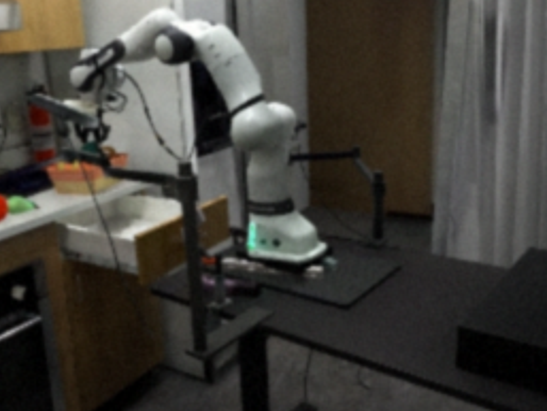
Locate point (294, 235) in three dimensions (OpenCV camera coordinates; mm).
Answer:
(50, 76, 1544)

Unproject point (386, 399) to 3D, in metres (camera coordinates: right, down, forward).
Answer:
(0.416, 0.733, 2.339)

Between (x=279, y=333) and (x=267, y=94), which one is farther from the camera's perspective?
(x=267, y=94)

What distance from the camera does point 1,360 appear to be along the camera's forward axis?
1668 mm

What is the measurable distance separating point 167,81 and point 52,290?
33.45 inches

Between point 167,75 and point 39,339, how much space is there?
1020mm

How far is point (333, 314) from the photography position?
1383mm

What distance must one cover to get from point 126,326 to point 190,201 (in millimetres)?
1232

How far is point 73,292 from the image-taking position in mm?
1923

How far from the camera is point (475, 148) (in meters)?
2.83

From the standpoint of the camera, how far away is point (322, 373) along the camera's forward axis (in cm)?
250.3

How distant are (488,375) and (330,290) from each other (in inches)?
17.07

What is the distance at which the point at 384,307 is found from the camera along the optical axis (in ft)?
4.63

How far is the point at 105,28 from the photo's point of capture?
2.20 metres

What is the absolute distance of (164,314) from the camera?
244.5cm

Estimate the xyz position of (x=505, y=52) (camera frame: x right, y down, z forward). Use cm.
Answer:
(100.2, -67.6, 272.5)

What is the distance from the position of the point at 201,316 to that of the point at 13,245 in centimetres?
81.7

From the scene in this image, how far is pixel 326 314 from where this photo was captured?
1.38 metres

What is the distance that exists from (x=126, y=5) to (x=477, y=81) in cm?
158.7
